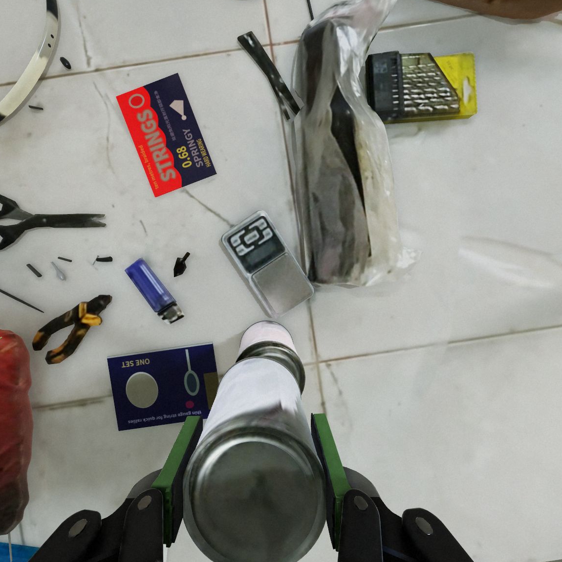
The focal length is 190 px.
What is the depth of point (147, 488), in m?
0.079
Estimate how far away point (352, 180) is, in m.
0.196
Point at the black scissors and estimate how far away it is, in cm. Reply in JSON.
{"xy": [43, 221], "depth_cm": 22.7}
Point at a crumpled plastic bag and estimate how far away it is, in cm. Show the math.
Position in the image: (354, 255)
Edge pixels: (337, 2), (367, 286)
Apparent span = sqrt((367 - 337)^2 + (286 - 2)^2) = 286 px
Physical span: about 31.6 cm
Depth = focal length * physical span / apparent span = 190 * 31.6 / 286 = 21.0 cm
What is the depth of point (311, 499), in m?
0.083
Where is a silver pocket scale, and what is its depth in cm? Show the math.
Position in the image: (255, 252)
Edge pixels: (239, 221), (296, 306)
Apparent span = sqrt((296 - 239)^2 + (306 - 221)^2) = 102 px
Physical span: about 11.7 cm
Depth = focal length * physical span / apparent span = 190 * 11.7 / 102 = 21.8 cm
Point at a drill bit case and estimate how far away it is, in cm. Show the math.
Position in the image: (399, 96)
Edge pixels: (365, 88), (475, 82)
Apparent span = sqrt((475 - 365)^2 + (88 - 82)^2) = 110 px
Physical span: about 13.5 cm
Depth = focal length * physical span / apparent span = 190 * 13.5 / 110 = 23.3 cm
